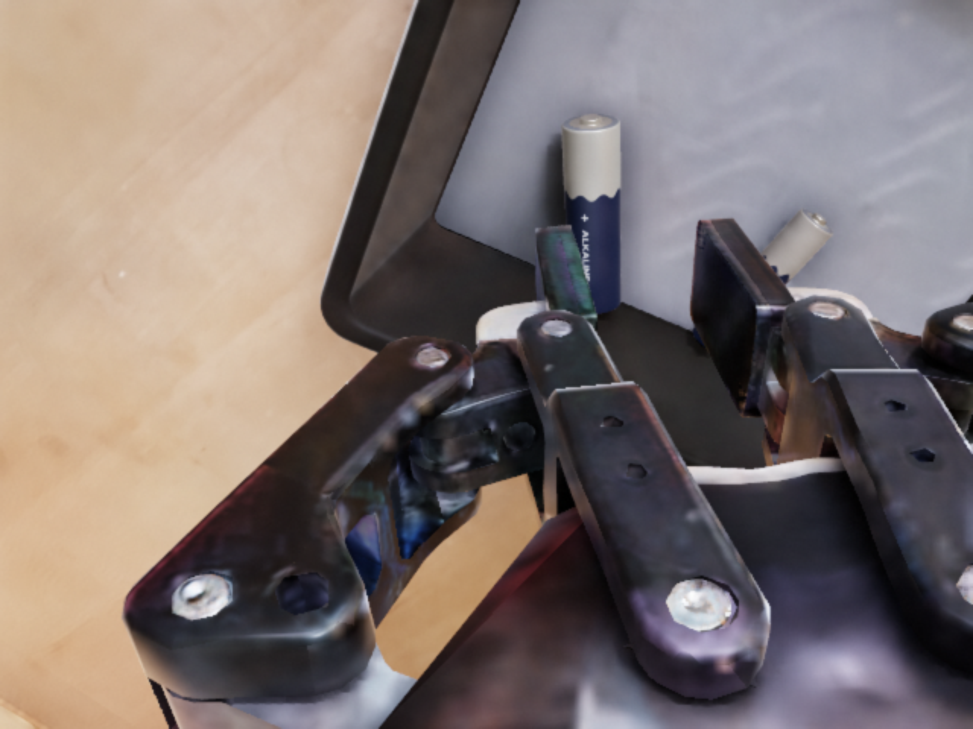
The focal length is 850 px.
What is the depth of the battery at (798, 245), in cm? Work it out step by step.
Actual span: about 1.0 cm
Endpoints: (781, 230), (811, 258)
Apparent span = sqrt((811 - 781)^2 + (258 - 230)^2) = 41 px
Depth = focal length * actual span / apparent span = 850 * 1.0 / 41 = 20.7 cm
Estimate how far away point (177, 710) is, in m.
0.084
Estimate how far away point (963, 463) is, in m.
0.087
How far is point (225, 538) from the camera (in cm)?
8.9
